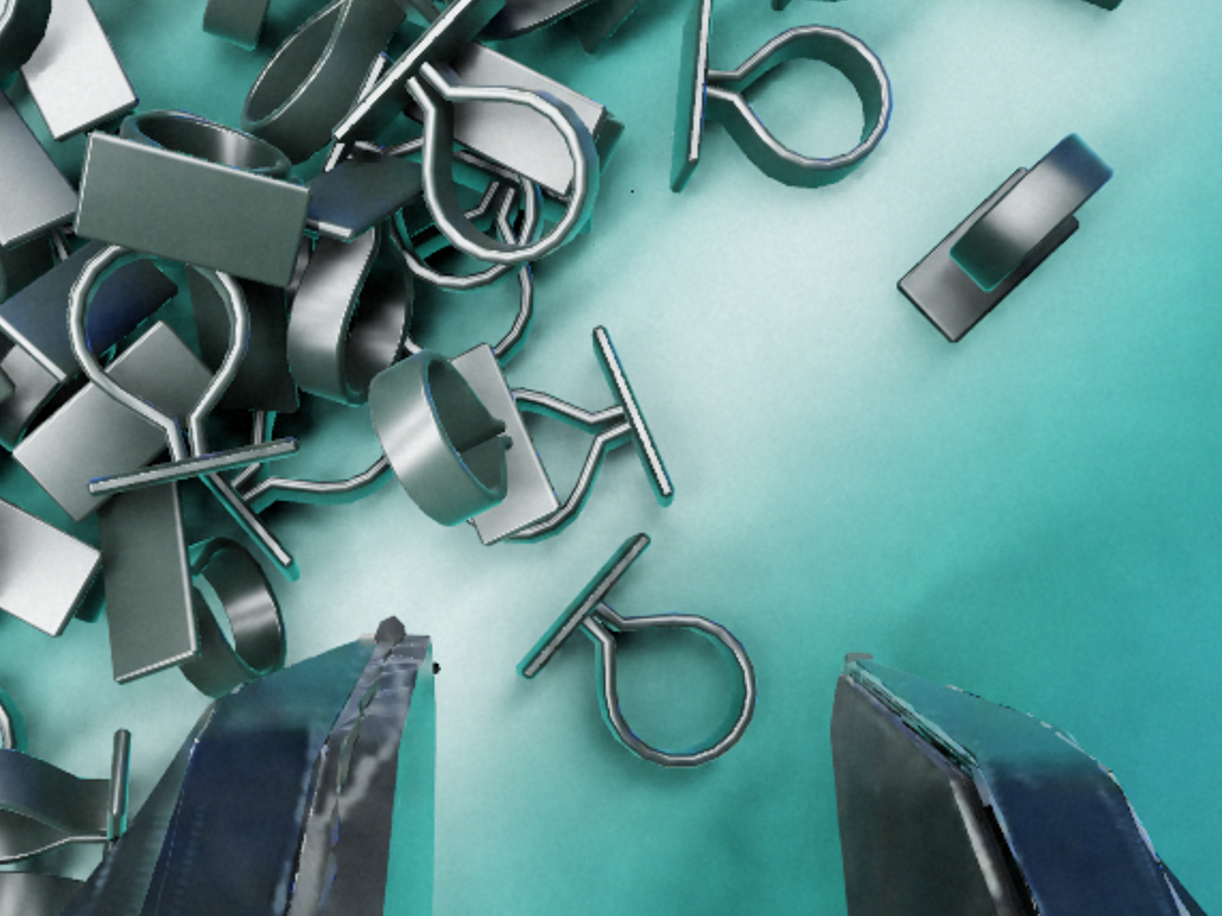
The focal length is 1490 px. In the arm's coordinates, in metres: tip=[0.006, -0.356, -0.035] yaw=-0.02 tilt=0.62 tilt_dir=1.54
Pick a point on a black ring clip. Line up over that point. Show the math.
Black ring clip: pixel (583, 606)
Where the gripper would land: (612, 678)
Offset right in the image ≈ -0.003 m
Offset up in the image ≈ 0.005 m
Image right, in the arm's axes = (cos(yaw), sin(yaw)) = (cos(-0.02), sin(-0.02)) = (1.000, -0.020)
Image up, in the arm's axes = (-sin(yaw), cos(yaw)) = (0.020, 1.000)
Move = offset right · image right + offset up · image up = -0.003 · (1.000, -0.020) + 0.005 · (0.020, 1.000) = (-0.003, 0.005) m
Goal = tip + move = (0.006, -0.356) + (-0.003, 0.005) = (0.003, -0.351) m
Length of the move = √((-0.003)² + 0.005²) = 0.006 m
Lined up already (within 0.02 m)? 0.006 < 0.02, so yes
